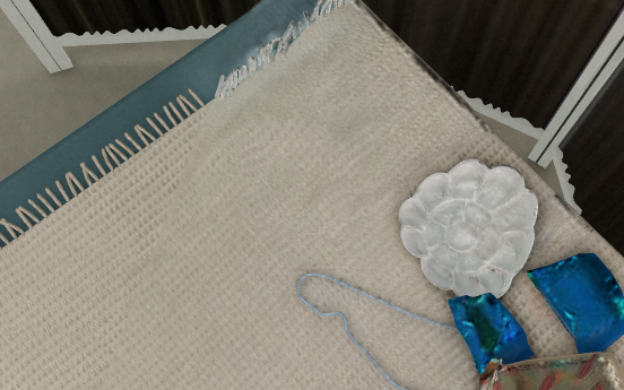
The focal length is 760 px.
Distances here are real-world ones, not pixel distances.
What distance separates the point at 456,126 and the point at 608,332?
0.321 m

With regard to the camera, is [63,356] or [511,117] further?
[511,117]

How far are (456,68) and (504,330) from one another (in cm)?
83.0

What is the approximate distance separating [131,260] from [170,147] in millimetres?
154

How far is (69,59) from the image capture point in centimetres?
183.1

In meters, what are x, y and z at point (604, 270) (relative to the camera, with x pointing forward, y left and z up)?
(0.911, -0.357, -0.092)

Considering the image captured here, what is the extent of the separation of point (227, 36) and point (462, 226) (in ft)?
1.335

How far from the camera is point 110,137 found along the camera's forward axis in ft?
3.270

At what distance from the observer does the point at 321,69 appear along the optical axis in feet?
3.342

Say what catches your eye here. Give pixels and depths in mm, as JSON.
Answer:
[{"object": "white flower shaped tray", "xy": [460, 231], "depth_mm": 943}, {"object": "blue packet", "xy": [606, 311], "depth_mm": 892}]

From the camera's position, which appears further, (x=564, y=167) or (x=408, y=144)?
(x=564, y=167)

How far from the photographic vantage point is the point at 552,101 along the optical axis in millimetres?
1507

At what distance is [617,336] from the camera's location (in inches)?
35.18

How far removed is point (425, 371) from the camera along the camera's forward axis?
89.4 centimetres

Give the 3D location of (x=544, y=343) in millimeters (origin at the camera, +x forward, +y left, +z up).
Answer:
(901, -281, -179)

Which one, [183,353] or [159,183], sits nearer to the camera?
[183,353]

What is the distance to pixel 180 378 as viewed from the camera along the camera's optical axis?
897 mm

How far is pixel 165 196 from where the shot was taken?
3.175ft
